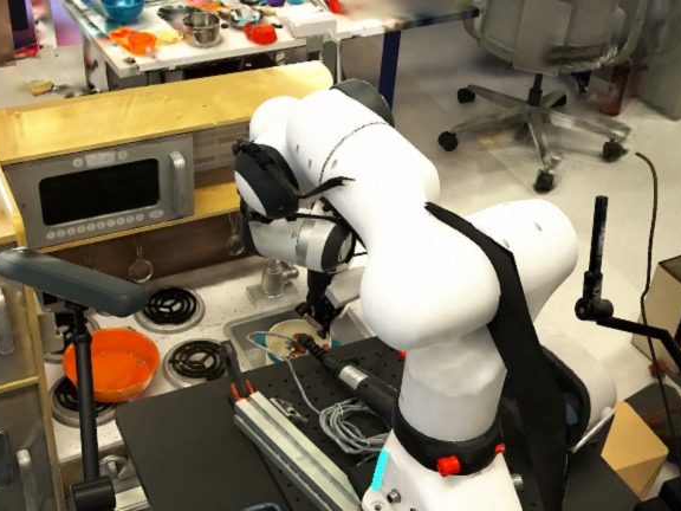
What depth does the camera see the hanging round utensil located at (142, 270) at in centimeters? A rough figure will do. Write numbers in words. -> One hundred seventy-nine centimetres.
Which one is closer to the lens, the microwave door located at (151, 189) or the black cylinder located at (384, 393), in this image? -> The black cylinder.
Along the viewing direction, how far away is the spot at (356, 480) in centimeters? A rough figure will do. Write numbers in words. -> One hundred eighteen centimetres.
Work out whether the spot at (82, 345) or the chair located at (575, 34) is the more distant one. -> The chair located at (575, 34).
Depth reading at the spot at (149, 491) in centimeters? A rough figure will do. Write numbers in words. -> One hundred twenty-three centimetres.
More than 90 centimetres between the camera and the spot at (51, 200)? Write 1 for yes and 0 for no. -> 1
Is the spot at (231, 359) or the spot at (101, 368) the nearer one? -> The spot at (231, 359).
